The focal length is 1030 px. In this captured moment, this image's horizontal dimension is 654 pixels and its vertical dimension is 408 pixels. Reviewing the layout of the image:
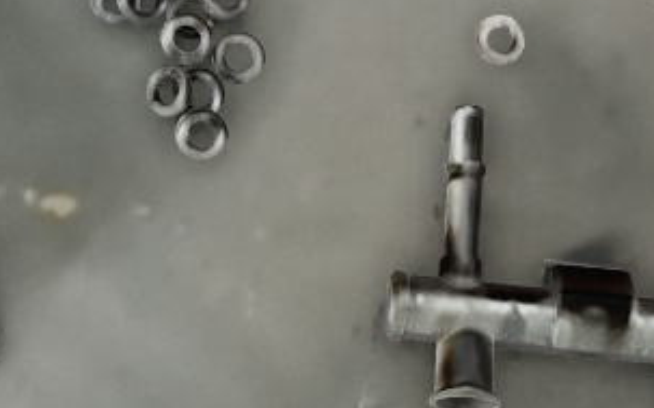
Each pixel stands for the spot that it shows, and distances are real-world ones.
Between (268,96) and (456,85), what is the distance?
54mm

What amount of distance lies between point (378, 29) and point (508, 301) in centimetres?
8.7

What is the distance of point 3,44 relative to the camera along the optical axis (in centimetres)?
29.2

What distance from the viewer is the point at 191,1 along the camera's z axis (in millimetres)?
294

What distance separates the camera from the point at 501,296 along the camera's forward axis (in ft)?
0.901

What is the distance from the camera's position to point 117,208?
0.949ft

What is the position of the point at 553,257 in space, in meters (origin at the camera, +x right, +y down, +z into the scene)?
(0.064, 0.015, 0.296)

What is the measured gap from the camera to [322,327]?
29.0 cm

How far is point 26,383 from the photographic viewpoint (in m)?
0.283

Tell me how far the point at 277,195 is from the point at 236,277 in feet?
0.085

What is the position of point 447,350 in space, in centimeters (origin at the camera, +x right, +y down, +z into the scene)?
(3.2, 3.8, 27.0)

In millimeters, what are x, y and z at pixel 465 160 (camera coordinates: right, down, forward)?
(38, -12, 284)

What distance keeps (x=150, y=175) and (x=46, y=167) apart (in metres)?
0.029

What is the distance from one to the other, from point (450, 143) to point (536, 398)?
0.076 meters

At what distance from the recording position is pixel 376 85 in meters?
0.297

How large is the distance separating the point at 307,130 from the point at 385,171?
2.5 centimetres

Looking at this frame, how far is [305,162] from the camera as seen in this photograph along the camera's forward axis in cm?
29.4

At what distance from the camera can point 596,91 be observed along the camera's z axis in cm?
30.1
